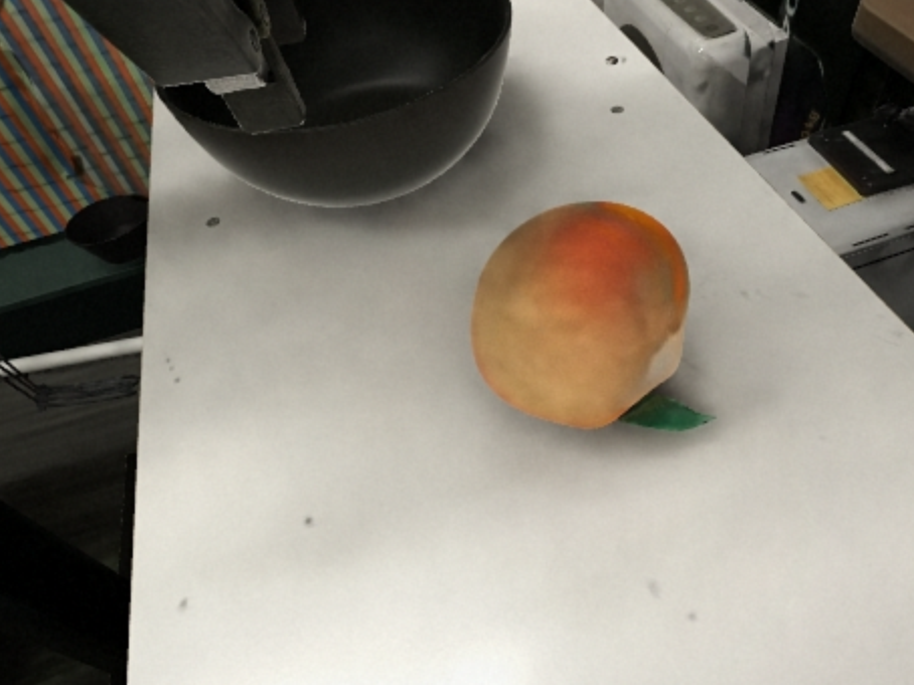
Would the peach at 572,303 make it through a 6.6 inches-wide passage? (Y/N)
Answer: Y
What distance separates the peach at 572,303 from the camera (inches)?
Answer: Approximately 7.5 inches
